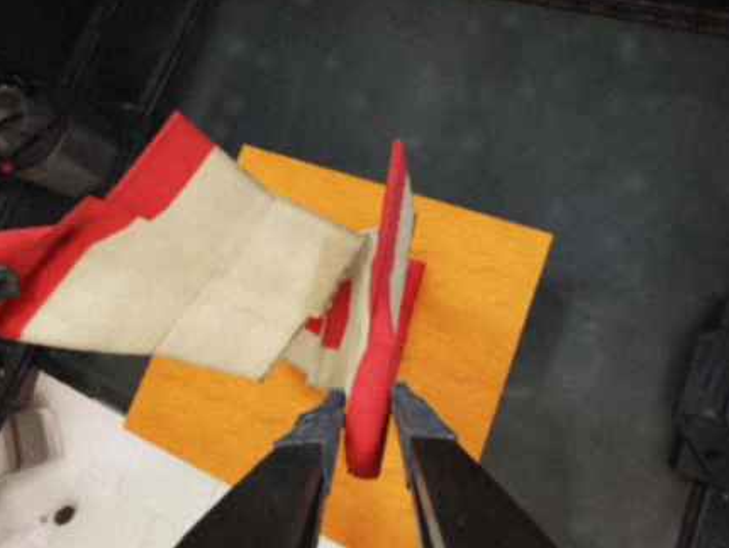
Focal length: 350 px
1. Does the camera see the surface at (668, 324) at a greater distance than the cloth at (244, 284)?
yes
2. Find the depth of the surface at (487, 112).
~47.6 cm
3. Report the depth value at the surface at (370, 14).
~53.9 cm
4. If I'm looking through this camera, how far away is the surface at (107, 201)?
~15.7 cm
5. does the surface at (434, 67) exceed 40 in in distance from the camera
no
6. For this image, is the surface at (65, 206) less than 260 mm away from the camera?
no
